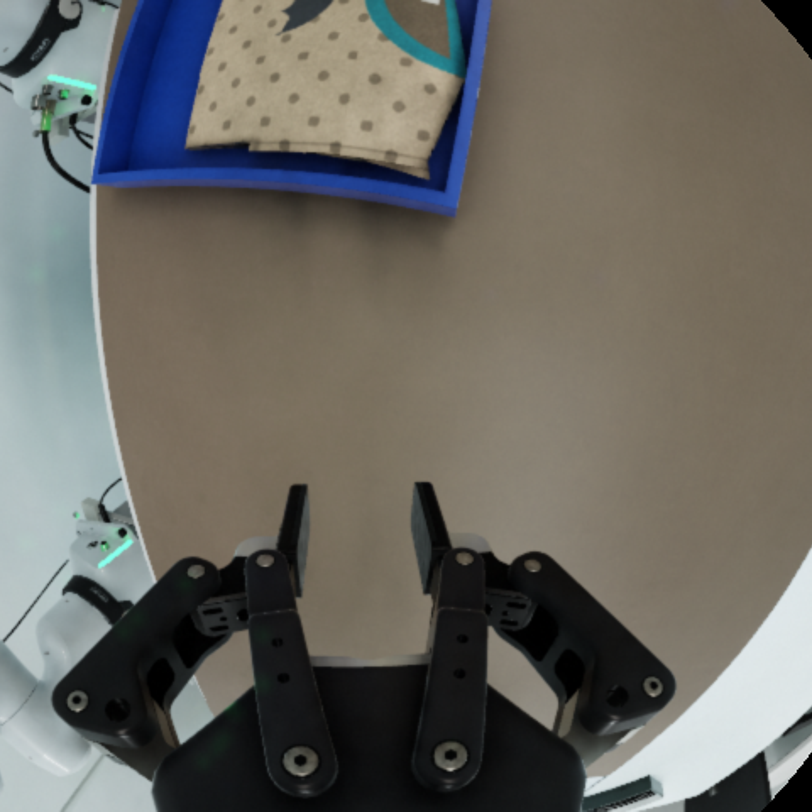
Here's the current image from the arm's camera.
Lining my fingers up with pixel (467, 450) takes a sideways move of 0.084 metres to the right.
In the end effector frame, the vertical misalignment between the approach axis and pixel (684, 581) is 0.174 metres down.
To face pixel (598, 66) head-on, the hand should translate 0.169 metres to the right and 0.245 metres up.
Ignoring sideways offset, pixel (598, 66) is ahead of the fingertips along the tool axis by 0.121 metres.
